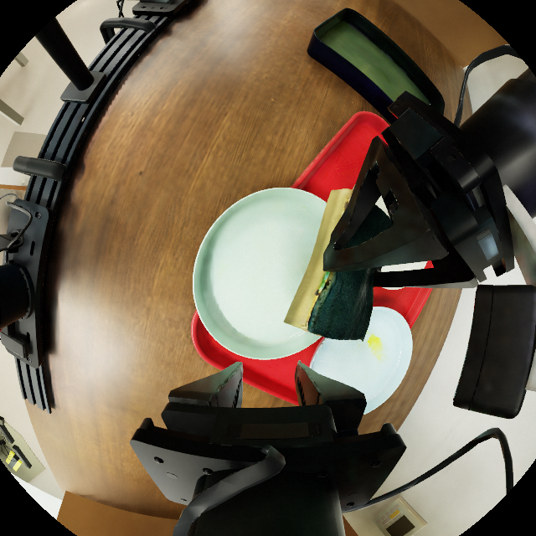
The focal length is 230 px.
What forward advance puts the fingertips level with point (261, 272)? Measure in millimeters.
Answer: Point (261, 272) is 90 millimeters ahead.
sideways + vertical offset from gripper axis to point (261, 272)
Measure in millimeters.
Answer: The gripper should go 8 millimeters to the left and 55 millimeters up.
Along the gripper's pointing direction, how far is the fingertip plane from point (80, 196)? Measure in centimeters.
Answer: Roughly 5 centimeters ahead of the tips.
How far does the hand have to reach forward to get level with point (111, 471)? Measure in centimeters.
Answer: I'd say 1 centimeter.
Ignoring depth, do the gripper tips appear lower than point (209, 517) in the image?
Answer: No.
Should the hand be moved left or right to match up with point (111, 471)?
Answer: I'd say left.
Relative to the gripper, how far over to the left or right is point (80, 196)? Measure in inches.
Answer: Just about 8 inches to the left.
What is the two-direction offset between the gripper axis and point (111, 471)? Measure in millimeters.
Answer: Aligning the claw with point (111, 471) in the end effector's frame takes 290 millimeters to the left and 309 millimeters down.
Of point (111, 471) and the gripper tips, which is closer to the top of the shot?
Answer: The gripper tips are closer to the top edge than point (111, 471).
